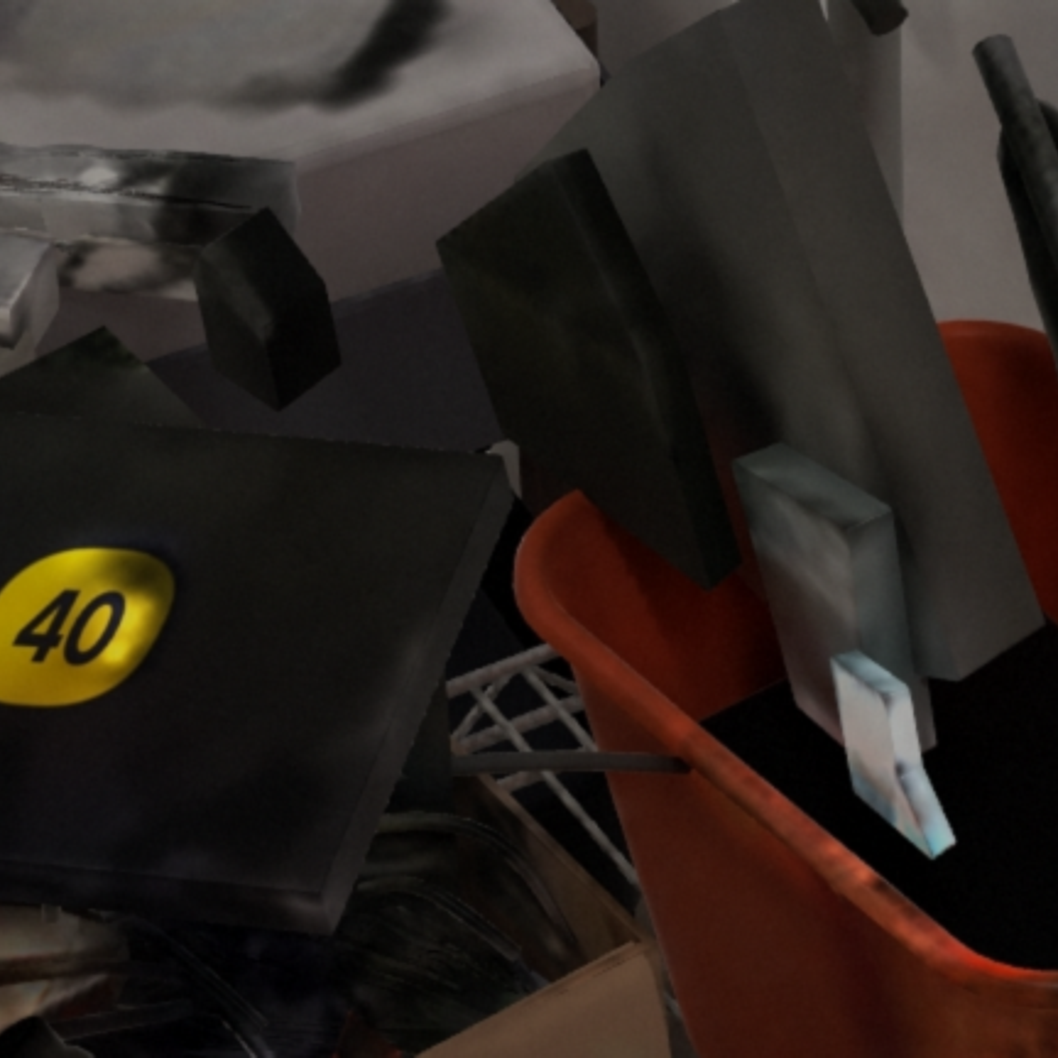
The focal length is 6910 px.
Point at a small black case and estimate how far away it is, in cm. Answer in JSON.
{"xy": [273, 282], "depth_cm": 216.8}
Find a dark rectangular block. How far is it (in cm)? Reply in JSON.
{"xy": [552, 319], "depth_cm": 214.0}
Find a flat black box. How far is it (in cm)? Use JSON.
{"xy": [260, 735], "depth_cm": 197.4}
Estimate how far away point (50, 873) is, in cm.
195.8
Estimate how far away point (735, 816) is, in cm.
209.7
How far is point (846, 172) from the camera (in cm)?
208.5
